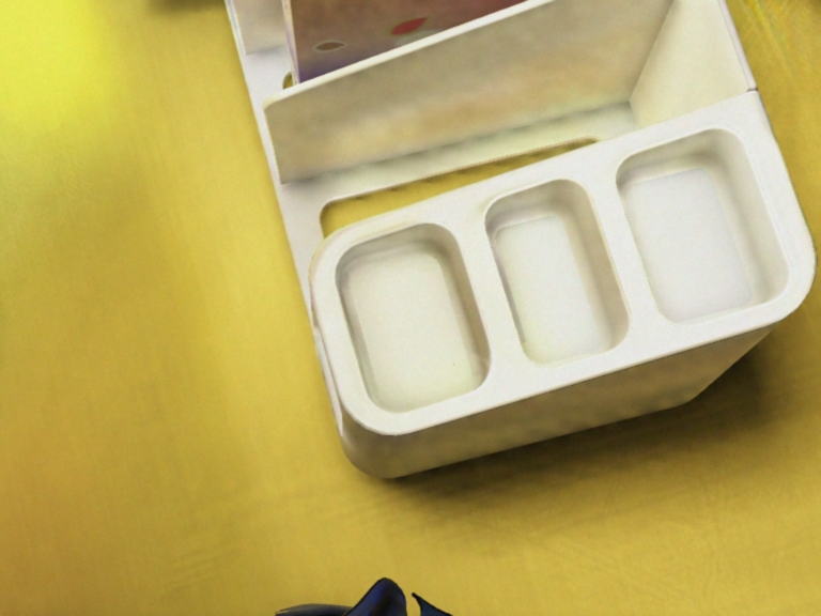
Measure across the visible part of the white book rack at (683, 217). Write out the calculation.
Actual size ≈ 22.5 cm
Edges: (491, 13), (598, 425)
Size in pixels = √((598 − 491)² + (425 − 13)²) = 426 px
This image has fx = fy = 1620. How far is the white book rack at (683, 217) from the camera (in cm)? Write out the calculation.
Depth = focal length × actual size ÷ size in pixels = 1620 × 22.5 ÷ 426 = 85.6 cm
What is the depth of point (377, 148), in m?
0.933
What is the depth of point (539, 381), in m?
0.763
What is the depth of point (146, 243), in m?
0.945
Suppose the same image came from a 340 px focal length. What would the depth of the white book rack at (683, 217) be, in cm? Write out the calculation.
Depth = focal length × actual size ÷ size in pixels = 340 × 22.5 ÷ 426 = 18.0 cm
